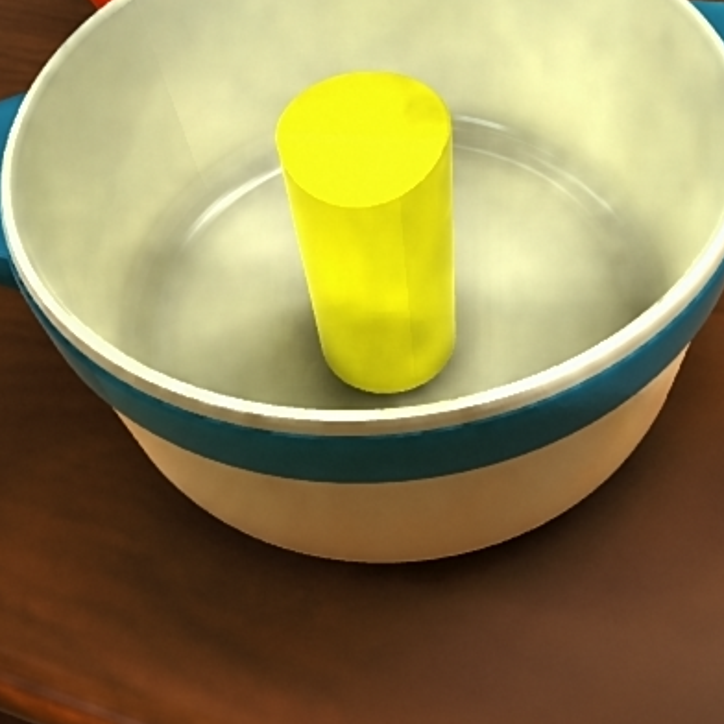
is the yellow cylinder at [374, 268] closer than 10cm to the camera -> No
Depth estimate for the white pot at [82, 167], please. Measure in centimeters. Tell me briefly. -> Estimated at 16.7cm.
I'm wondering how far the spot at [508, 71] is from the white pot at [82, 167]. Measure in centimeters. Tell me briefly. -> Approximately 9.5cm.
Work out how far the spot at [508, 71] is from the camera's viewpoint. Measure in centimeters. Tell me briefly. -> It's 19.5cm away.
